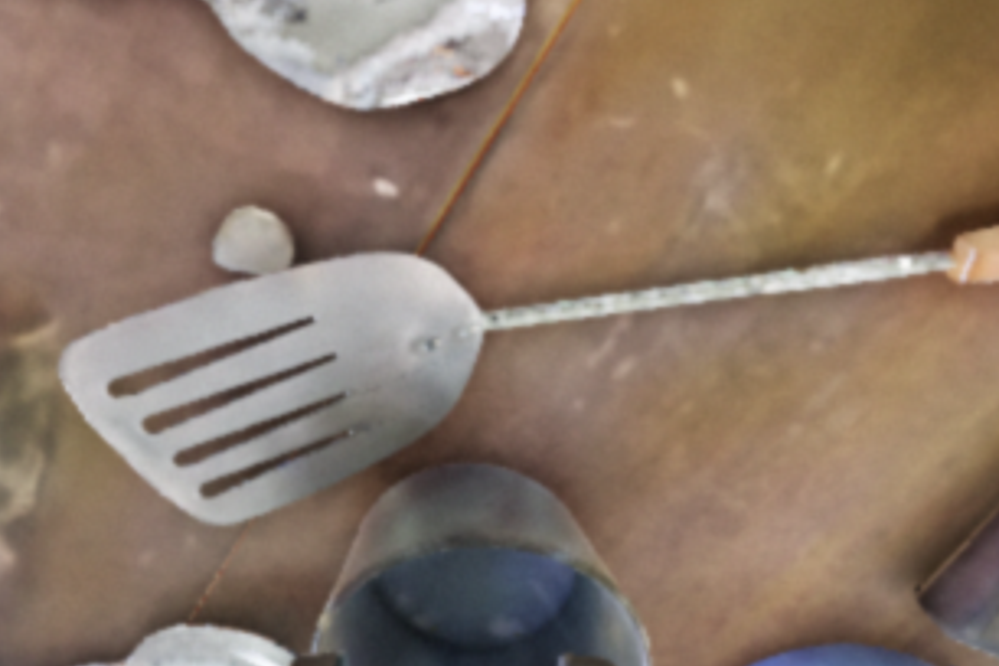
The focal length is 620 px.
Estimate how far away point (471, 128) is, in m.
0.148
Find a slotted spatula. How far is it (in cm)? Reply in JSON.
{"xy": [416, 334], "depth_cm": 15.5}
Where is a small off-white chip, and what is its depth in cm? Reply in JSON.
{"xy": [239, 249], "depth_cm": 15.2}
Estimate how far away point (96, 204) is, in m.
0.154
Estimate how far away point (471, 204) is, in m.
0.154
